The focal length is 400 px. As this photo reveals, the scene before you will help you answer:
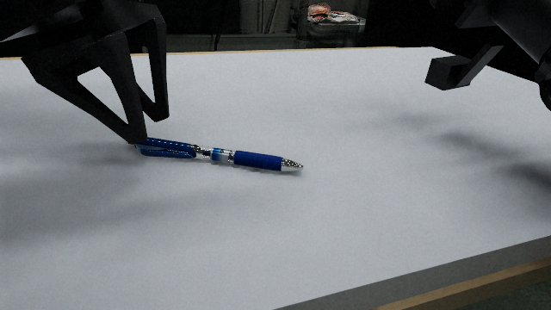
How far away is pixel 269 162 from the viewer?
0.311 metres

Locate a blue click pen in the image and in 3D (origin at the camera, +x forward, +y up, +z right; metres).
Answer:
(184, 150), at (0.322, 0.004, -0.073)

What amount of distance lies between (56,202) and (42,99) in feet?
0.677

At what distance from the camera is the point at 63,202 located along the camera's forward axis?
0.864 feet

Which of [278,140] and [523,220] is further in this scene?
[278,140]

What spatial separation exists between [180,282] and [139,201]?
0.082 meters

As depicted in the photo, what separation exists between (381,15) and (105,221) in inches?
61.52

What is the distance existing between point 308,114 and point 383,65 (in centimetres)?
25.8

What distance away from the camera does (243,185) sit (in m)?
0.295

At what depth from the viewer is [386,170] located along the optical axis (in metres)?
0.330

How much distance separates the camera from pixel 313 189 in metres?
0.297

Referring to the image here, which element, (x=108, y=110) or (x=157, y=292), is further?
(x=108, y=110)

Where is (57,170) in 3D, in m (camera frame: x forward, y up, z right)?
(0.299, -0.011, -0.163)

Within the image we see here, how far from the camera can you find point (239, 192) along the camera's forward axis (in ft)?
0.941

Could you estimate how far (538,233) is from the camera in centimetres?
26.5

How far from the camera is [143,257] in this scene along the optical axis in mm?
224

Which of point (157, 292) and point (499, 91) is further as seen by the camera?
point (499, 91)

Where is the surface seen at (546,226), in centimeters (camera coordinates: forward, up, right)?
(27.3, -4.8, 18.5)
